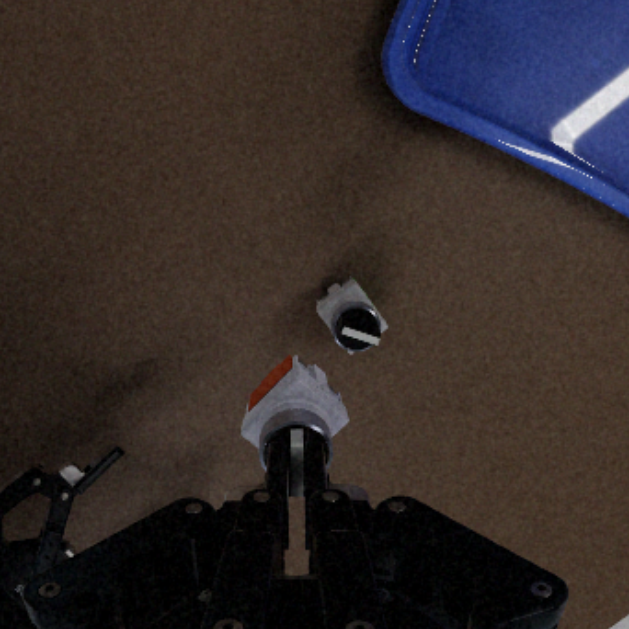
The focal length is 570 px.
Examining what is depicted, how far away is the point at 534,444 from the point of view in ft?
1.321

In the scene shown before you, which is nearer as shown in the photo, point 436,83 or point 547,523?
point 436,83

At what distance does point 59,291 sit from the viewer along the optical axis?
1.192 feet

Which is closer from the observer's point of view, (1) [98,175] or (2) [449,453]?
(1) [98,175]

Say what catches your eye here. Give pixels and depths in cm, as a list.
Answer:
- blue tray (618, 50): 33.3 cm
- white switch (354, 308): 31.3 cm

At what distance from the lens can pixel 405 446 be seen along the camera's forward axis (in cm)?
39.9

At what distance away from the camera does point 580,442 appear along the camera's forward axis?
0.404 m

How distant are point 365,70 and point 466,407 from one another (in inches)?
9.37

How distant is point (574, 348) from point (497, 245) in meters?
0.098

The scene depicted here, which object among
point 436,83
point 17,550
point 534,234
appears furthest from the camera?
point 534,234

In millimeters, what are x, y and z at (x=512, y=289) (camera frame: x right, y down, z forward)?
(134, -19, 375)

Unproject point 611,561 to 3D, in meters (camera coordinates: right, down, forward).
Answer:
(0.273, 0.215, 0.435)

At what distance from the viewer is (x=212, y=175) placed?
0.351 meters

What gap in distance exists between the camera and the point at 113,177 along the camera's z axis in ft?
1.141

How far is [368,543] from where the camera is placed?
0.145 metres

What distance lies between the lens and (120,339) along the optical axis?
37.3cm

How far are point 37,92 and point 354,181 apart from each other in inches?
8.54

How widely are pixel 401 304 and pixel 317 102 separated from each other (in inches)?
5.57
